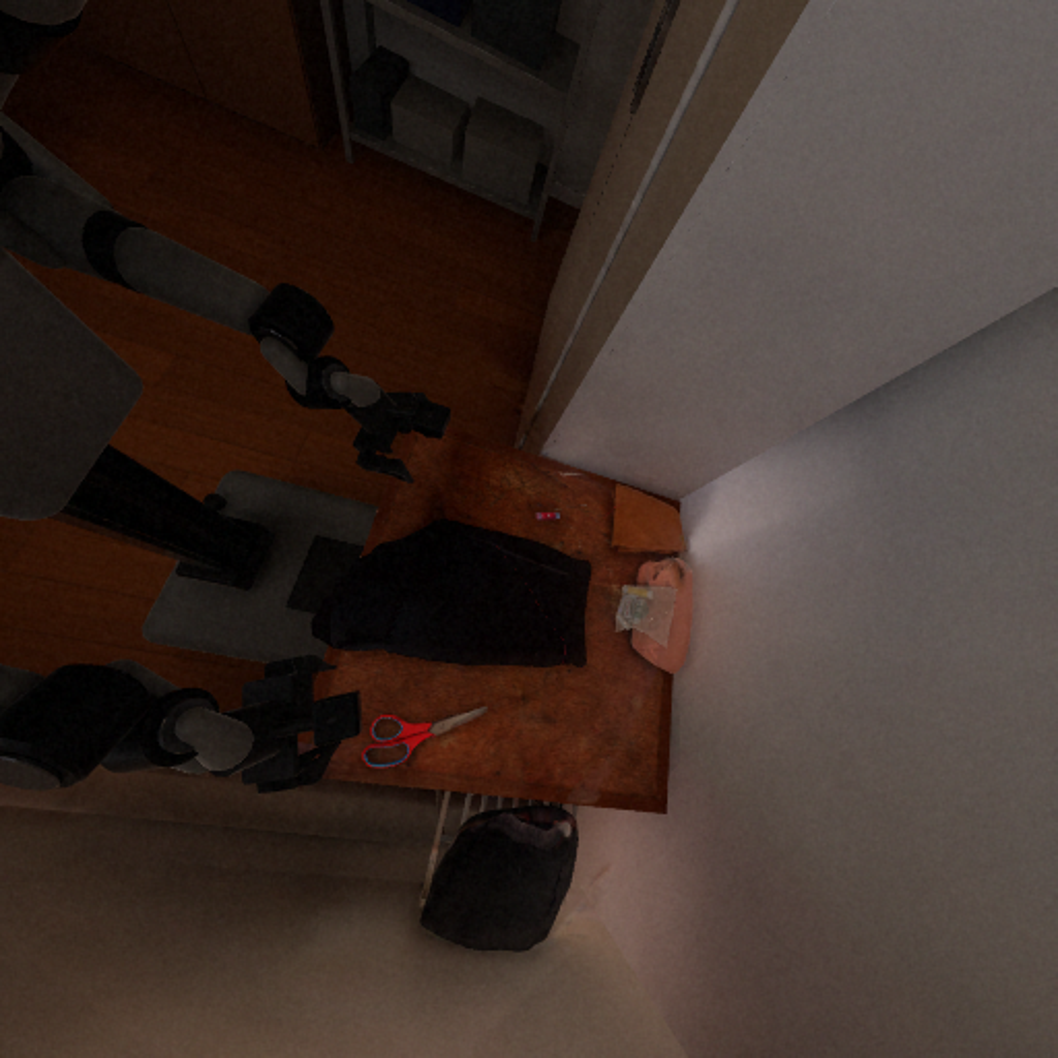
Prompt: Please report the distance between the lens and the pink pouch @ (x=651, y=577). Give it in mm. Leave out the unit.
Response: 744

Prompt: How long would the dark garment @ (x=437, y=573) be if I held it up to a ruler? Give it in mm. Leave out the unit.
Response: 466

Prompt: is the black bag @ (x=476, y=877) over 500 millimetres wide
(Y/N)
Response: N

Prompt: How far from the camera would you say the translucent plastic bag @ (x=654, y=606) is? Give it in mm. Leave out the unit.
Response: 704

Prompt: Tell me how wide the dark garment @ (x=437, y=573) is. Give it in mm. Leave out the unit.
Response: 260

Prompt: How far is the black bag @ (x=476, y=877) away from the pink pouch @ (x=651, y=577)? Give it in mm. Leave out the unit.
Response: 606

